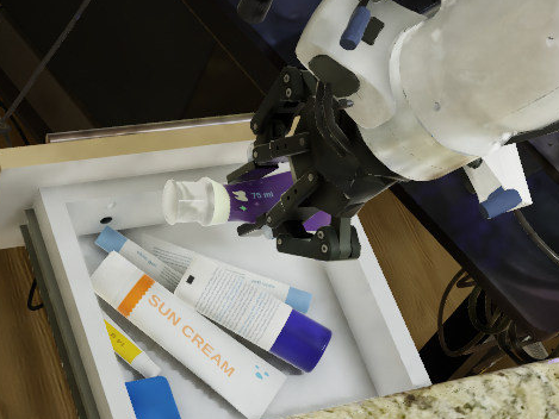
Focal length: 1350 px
Operator: Quick one: depth of the lotion bottle near <254, 305>?
A) 99.7 cm
B) 158.0 cm
Robot: A
Operator: Tell me the distance between pixel <230, 338> and the lotion bottle near <254, 305>.
A) 3.2 cm
B) 5.9 cm
C) 1.7 cm
Robot: A
Operator: Does pixel <333, 386> fall at a range of less than 40 cm from the camera?
A) No
B) Yes
Robot: A
Operator: What's the distance from my viewpoint to pixel <411, 383>?
A) 902.4 cm
B) 432.1 cm
C) 99.1 cm
D) 206.9 cm
Robot: C
Operator: How much is the distance from pixel <279, 296> to pixel <411, 383>?
A) 2.0 cm
B) 12.4 cm
C) 6.7 cm
D) 3.6 cm
Robot: B
Operator: Guess how far pixel <318, 122> is from the lens.
A) 39.1 cm
B) 80.1 cm
Robot: B
Operator: From this vantage point, how far off is pixel <279, 296>?
A) 49.6 cm
B) 103.7 cm
C) 11.4 cm
D) 23.7 cm
Robot: B
